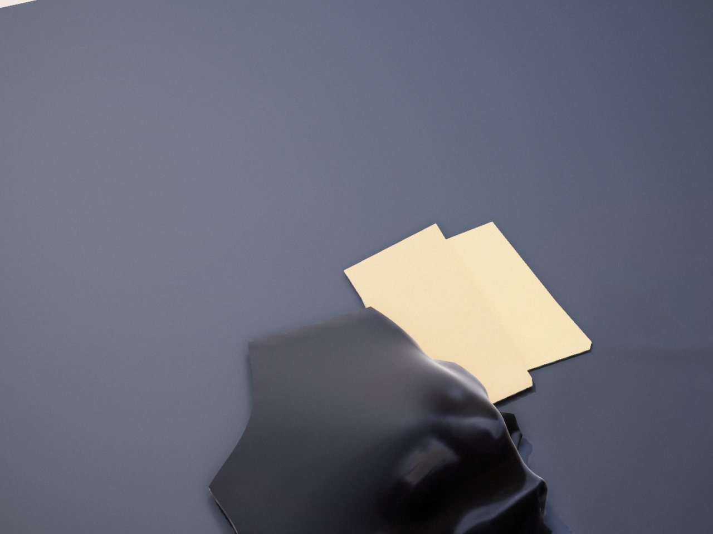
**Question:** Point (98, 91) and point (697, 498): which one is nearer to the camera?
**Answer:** Point (697, 498)

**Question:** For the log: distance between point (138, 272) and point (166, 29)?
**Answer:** 0.34 metres

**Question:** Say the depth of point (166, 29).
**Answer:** 2.14 metres

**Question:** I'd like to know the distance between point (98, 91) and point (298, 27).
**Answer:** 0.23 metres

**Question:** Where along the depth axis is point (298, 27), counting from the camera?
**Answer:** 2.12 metres

